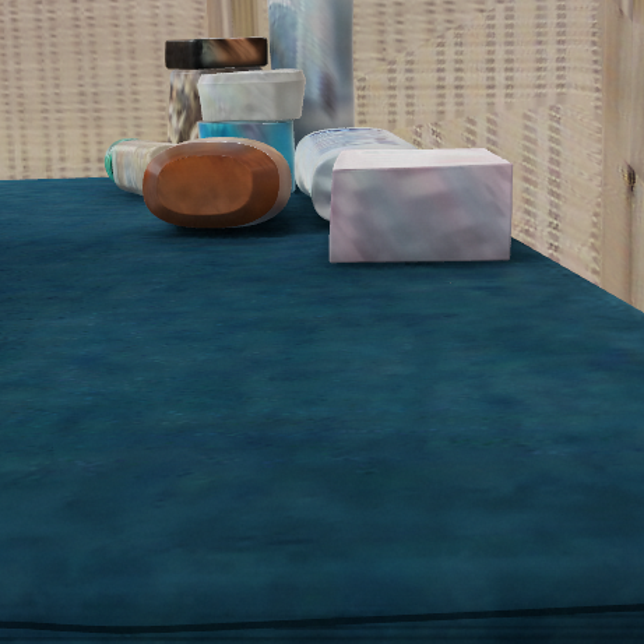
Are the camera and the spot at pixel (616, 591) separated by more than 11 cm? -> yes
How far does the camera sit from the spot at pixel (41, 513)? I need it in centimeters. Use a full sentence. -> In camera coordinates, the spot at pixel (41, 513) has a depth of 17.9 cm.
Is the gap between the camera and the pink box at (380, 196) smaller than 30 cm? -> no
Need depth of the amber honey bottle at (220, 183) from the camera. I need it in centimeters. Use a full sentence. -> In camera coordinates, the amber honey bottle at (220, 183) has a depth of 48.0 cm.
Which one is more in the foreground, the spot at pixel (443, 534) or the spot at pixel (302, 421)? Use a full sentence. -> Of the spot at pixel (443, 534) and the spot at pixel (302, 421), the lower depth value goes to the spot at pixel (443, 534).
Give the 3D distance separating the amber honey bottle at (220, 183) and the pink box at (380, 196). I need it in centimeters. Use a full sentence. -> Taking depth into account, the amber honey bottle at (220, 183) and the pink box at (380, 196) are 10.5 cm apart.
